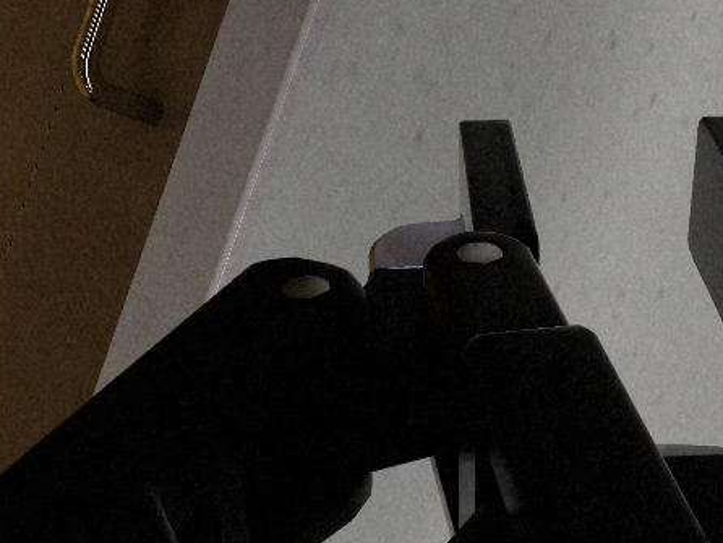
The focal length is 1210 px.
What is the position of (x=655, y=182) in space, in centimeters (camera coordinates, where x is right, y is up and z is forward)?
(8.5, 2.6, 34.4)

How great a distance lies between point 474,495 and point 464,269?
0.025 metres

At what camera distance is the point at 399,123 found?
0.288 metres

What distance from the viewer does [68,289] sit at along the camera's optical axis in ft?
1.337

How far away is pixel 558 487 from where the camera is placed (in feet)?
0.281

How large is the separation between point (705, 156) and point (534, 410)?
0.261 feet

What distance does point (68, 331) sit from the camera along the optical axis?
0.401 m

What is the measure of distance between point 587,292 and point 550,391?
25.0 centimetres

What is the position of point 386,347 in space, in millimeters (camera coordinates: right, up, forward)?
(3, -8, 121)

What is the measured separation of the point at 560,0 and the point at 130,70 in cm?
16.3

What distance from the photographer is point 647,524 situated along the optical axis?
8.2cm

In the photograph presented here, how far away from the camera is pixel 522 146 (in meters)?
0.312

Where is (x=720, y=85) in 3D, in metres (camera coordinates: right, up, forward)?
(0.105, 0.054, 0.348)

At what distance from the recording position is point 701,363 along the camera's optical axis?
0.380 metres

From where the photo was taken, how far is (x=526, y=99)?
1.010 feet

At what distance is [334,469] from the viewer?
12.5 cm
